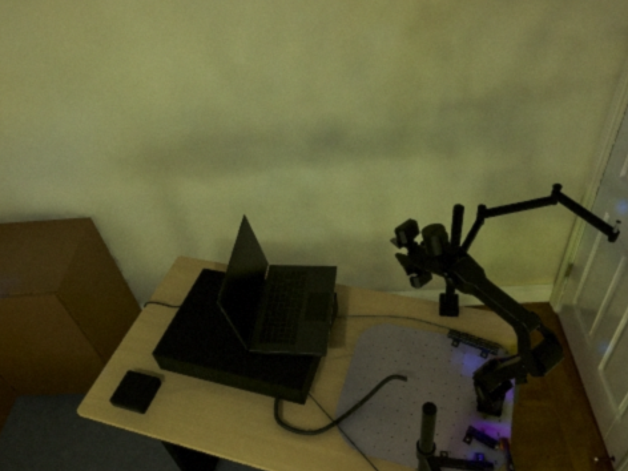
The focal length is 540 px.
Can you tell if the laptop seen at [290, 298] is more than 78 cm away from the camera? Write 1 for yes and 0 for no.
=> 1
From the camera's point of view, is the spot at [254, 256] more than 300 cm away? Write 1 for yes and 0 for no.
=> 0
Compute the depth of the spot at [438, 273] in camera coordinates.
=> 131 cm
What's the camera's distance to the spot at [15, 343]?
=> 239 cm
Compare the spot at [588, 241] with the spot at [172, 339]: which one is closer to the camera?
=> the spot at [172, 339]
